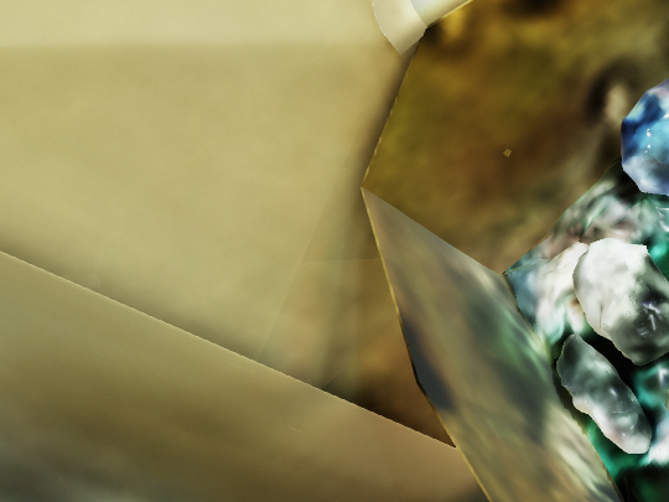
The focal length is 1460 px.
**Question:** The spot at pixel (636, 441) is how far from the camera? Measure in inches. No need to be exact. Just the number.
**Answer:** 29

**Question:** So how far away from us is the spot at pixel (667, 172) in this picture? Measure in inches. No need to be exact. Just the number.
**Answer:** 30

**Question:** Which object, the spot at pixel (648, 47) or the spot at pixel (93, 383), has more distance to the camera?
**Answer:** spot at pixel (648, 47)

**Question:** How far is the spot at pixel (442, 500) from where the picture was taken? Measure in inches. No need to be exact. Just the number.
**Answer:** 31

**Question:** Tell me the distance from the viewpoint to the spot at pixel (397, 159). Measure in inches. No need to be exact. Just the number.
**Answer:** 29

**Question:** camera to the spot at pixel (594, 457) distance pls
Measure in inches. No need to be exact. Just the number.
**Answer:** 30

